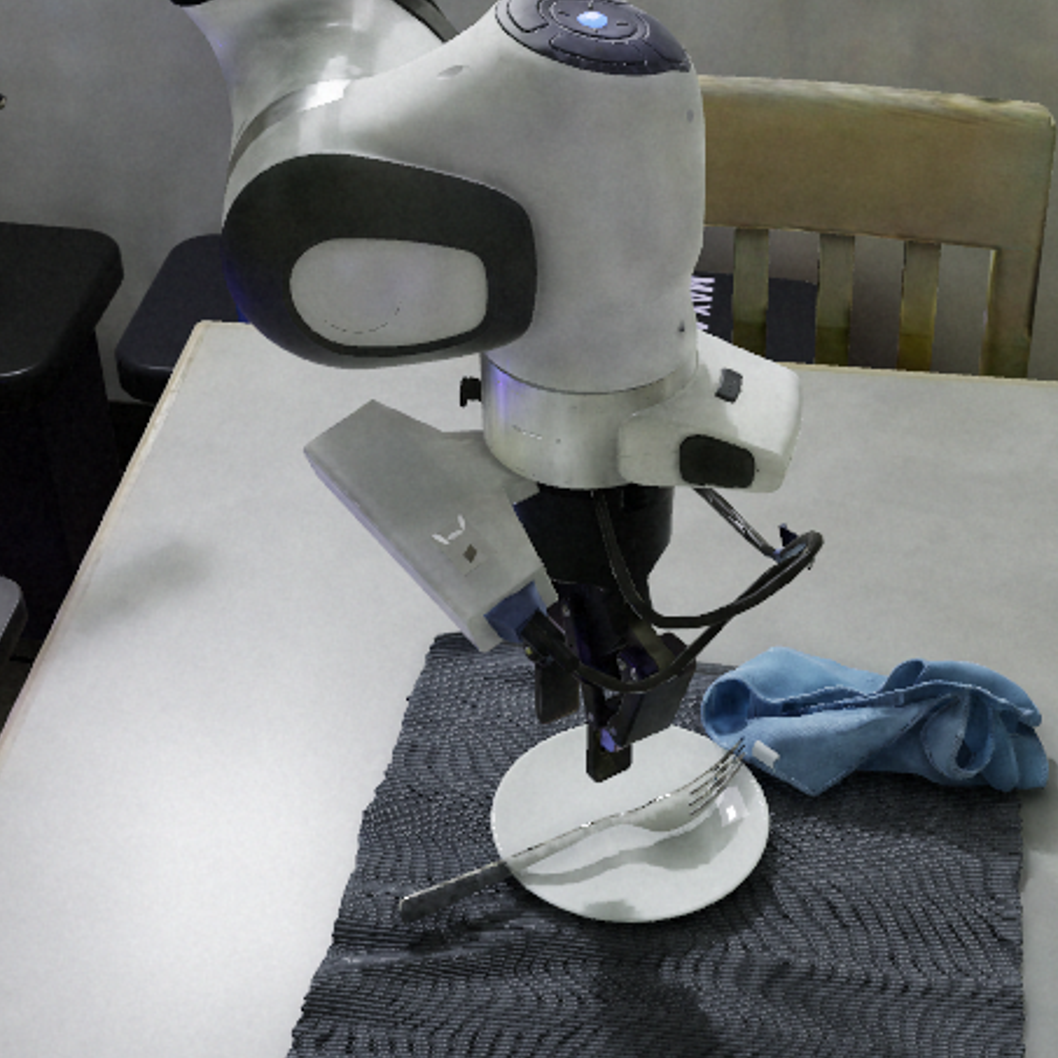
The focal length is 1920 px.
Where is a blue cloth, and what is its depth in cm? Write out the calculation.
Location: (949, 720)
Opposite edges: (701, 713), (1041, 740)
Apparent span = √((1041 − 701)² + (740 − 713)²) = 341 px
Physical span ≈ 18.2 cm
Depth = focal length × physical span ÷ apparent span = 1920 × 18.2 ÷ 341 = 102.5 cm
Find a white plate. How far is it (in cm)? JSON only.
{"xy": [634, 893], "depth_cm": 93.4}
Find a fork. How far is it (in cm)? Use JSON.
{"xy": [414, 909], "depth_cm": 90.5}
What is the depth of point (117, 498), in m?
1.168
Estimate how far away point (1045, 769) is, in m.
1.012
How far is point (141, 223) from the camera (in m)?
2.221
